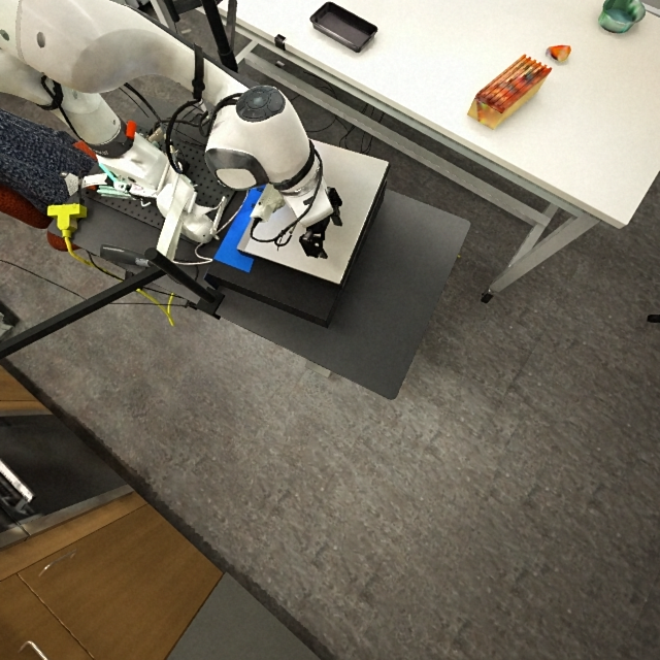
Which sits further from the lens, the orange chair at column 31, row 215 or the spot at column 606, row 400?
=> The spot at column 606, row 400 lies farther out.
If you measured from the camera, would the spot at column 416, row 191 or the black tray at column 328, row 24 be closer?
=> The black tray at column 328, row 24 is nearer.
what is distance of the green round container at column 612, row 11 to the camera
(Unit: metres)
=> Roughly 1.1 metres.
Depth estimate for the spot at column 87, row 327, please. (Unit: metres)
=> I'd estimate 1.7 metres.
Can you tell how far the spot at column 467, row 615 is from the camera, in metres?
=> Looks like 1.3 metres.
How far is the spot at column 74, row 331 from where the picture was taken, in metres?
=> 1.7 metres, roughly.
